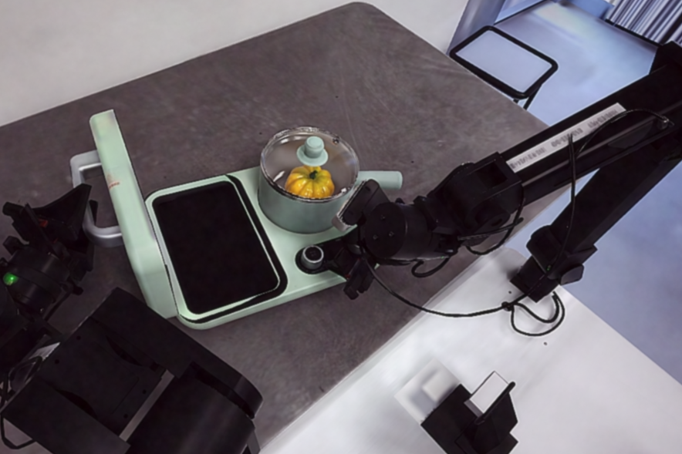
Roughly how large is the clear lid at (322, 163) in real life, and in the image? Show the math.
True size ≈ 15.5 cm
Opposite edges: (262, 163), (358, 163)
Apparent size = 358 - 262 = 96 px
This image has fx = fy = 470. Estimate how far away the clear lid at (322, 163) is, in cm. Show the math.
Distance = focal length * true size / apparent size = 470 * 15.5 / 96 = 75.9 cm
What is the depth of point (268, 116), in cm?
101.2
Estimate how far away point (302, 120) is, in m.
1.02
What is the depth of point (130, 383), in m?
0.28
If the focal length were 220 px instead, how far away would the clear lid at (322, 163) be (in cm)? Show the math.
Distance = focal length * true size / apparent size = 220 * 15.5 / 96 = 35.5 cm
